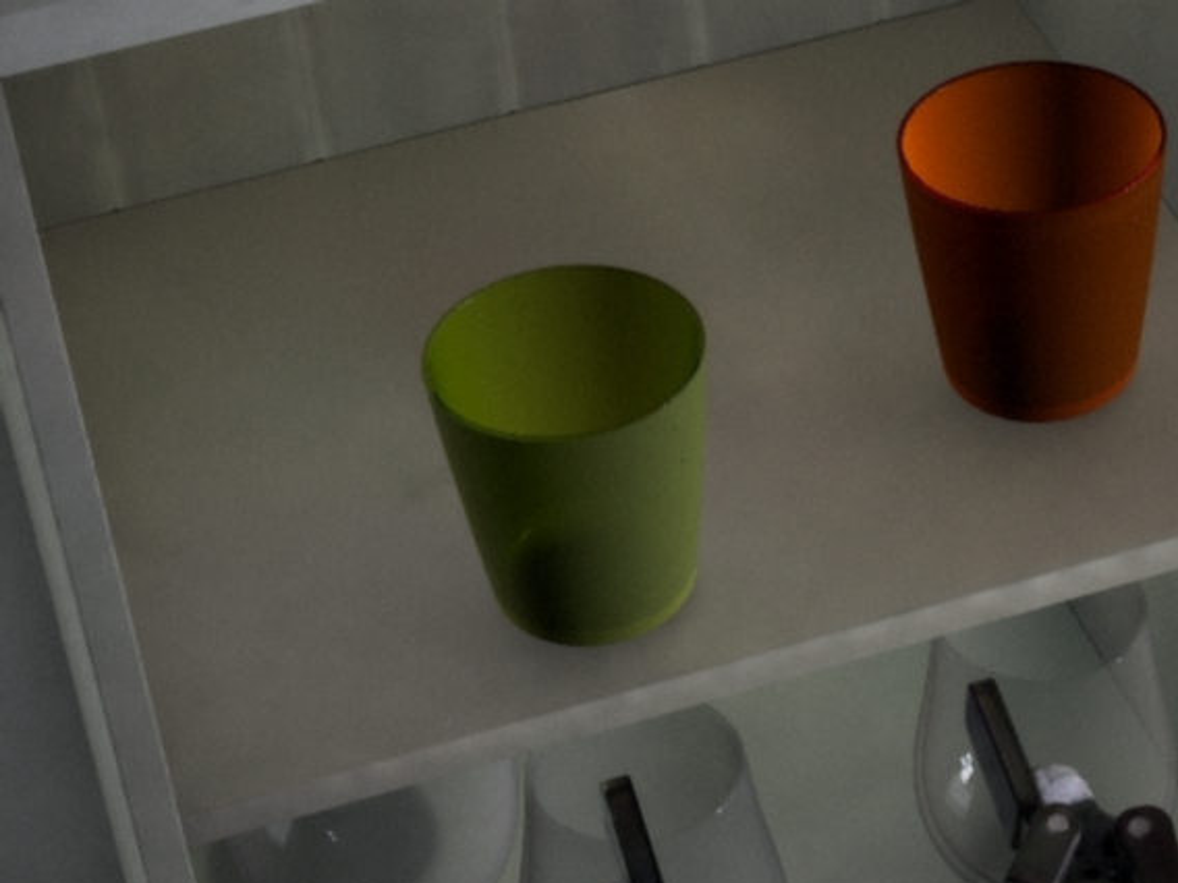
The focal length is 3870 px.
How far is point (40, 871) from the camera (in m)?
1.439
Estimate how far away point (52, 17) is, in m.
0.848
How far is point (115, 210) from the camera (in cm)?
124.4
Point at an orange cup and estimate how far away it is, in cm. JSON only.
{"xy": [1054, 156], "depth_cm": 113.7}
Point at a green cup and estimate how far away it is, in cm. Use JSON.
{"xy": [612, 392], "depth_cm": 108.1}
